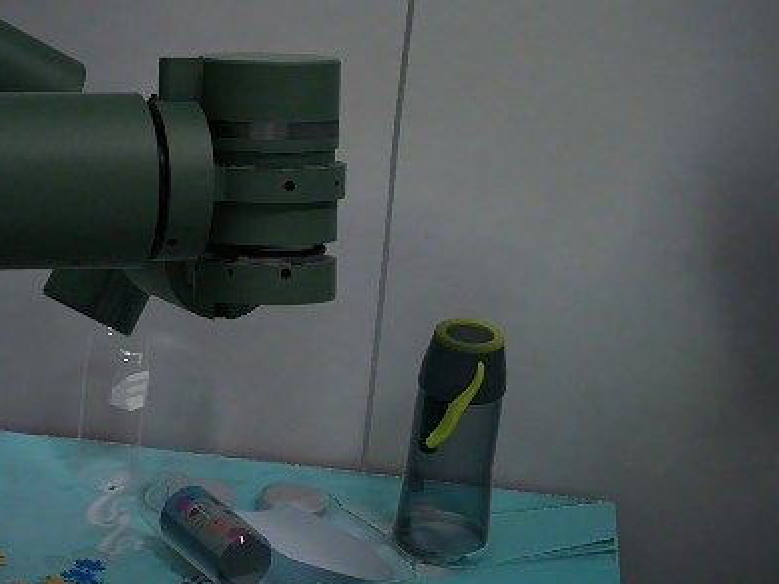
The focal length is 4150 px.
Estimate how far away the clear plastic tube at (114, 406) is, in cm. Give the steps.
Physical span: about 4.6 cm
Edge pixels: (81, 403), (143, 409)
Span in the image = sqrt((143 - 81)^2 + (409 - 403)^2) = 62 px
Distance = focal length * physical span / span in the image = 4150 * 4.6 / 62 = 307.9 cm
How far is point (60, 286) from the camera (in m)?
2.83
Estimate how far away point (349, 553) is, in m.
3.08
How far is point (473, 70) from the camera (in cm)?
307.3
